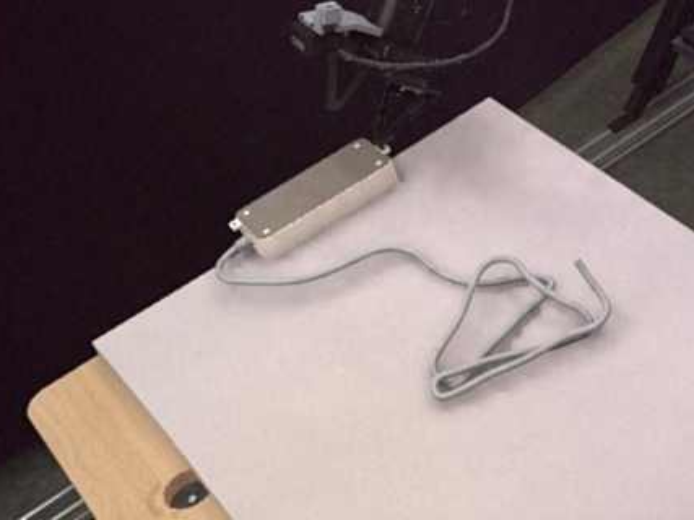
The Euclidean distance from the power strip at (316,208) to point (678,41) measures 0.43m.
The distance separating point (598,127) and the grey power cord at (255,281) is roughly 1.28m.
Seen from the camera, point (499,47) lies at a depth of 2.80m.
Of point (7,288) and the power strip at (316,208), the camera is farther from point (7,288).
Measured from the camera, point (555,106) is 2.89m away.
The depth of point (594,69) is 2.94m.
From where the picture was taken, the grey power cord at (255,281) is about 1.66m away.
